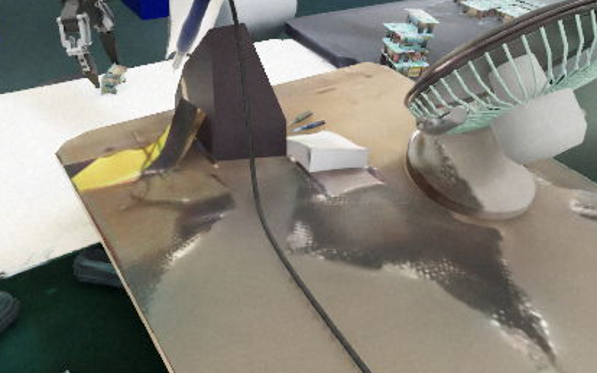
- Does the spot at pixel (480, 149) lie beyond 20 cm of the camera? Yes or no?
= Yes
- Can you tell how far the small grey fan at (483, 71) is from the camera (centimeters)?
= 43.7
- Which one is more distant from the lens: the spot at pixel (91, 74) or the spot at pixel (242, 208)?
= spot at pixel (91, 74)
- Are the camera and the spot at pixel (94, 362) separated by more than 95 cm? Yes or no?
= No
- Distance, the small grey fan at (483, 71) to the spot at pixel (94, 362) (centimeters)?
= 42.0
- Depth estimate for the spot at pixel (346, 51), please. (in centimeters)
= 96.2
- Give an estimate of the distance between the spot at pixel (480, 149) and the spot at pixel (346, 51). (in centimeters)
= 51.8
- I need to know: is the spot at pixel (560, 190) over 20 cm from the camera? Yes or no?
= Yes
